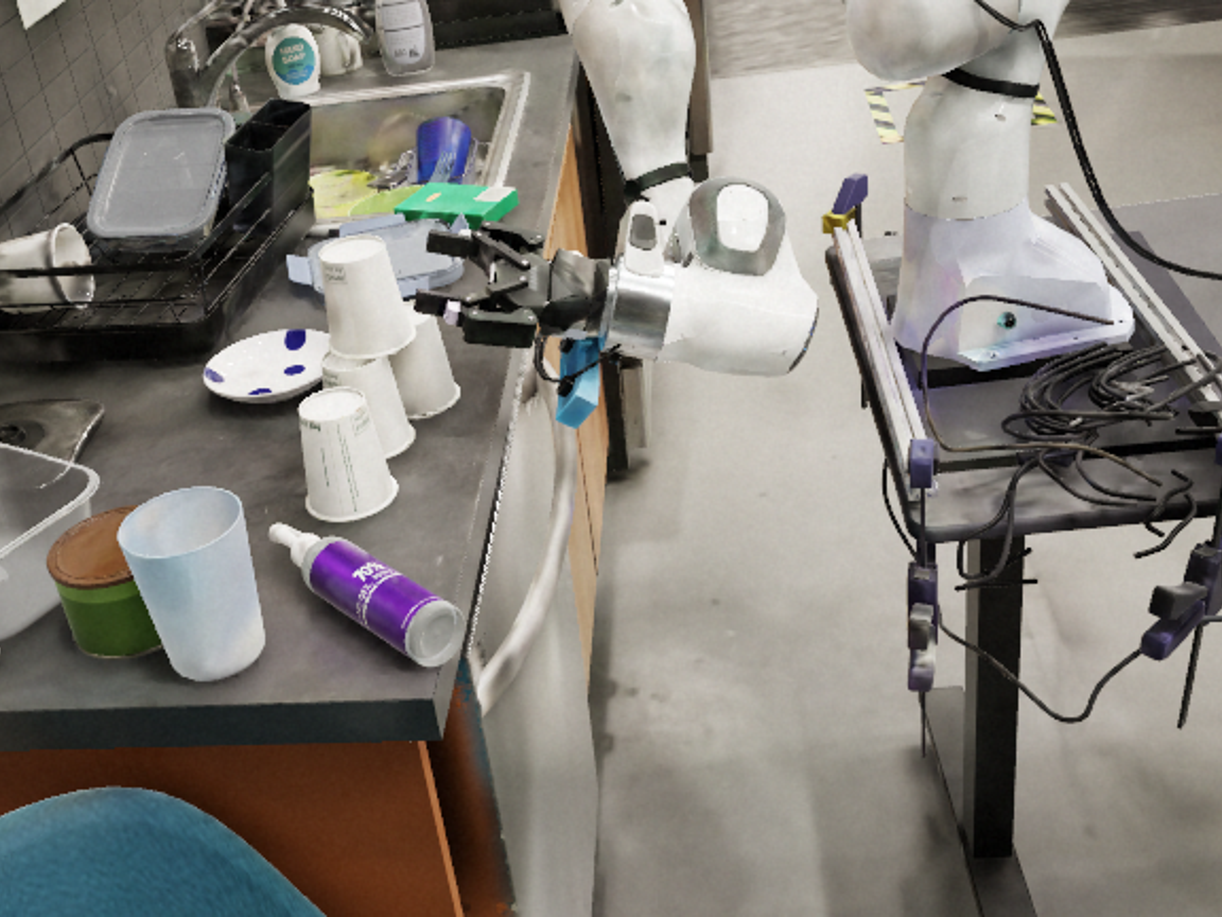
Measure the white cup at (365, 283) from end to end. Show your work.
Actual span ≈ 10.9 cm
Opposite edges: (361, 236), (373, 358)
Span in pixels = √((373 - 361)² + (358 - 236)²) = 123 px
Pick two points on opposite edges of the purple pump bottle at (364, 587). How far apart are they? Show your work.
Actual span ≈ 4.7 cm
Opposite edges: (348, 615), (381, 561)
Span in pixels = √((381 - 348)² + (615 - 561)²) = 63 px
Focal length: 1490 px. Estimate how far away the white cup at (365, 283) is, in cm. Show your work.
Distance = focal length · actual span / span in pixels = 1490 · 10.9 / 123 = 132.0 cm
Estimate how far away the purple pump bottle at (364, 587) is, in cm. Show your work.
Distance = focal length · actual span / span in pixels = 1490 · 4.7 / 63 = 111.2 cm
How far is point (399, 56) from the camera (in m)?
2.324
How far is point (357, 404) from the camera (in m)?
1.230
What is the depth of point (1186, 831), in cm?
191.1
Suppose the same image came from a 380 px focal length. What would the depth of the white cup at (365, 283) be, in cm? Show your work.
Distance = focal length · actual span / span in pixels = 380 · 10.9 / 123 = 33.7 cm
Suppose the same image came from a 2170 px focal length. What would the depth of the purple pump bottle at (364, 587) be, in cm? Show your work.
Distance = focal length · actual span / span in pixels = 2170 · 4.7 / 63 = 161.9 cm
